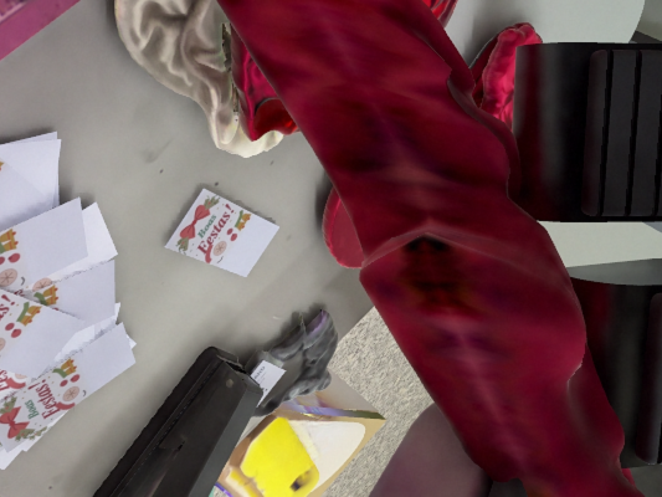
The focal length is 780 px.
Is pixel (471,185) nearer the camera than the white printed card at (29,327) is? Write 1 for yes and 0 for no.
1
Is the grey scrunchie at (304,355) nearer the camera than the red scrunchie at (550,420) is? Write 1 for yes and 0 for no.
0
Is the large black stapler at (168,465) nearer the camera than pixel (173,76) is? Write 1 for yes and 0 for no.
0
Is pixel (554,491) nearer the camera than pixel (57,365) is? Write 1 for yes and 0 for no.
1
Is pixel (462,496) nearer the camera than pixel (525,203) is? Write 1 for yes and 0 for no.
1
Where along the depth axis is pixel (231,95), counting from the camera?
roughly 32.6 centimeters
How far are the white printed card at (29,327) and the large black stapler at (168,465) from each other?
roughly 15.4 centimeters
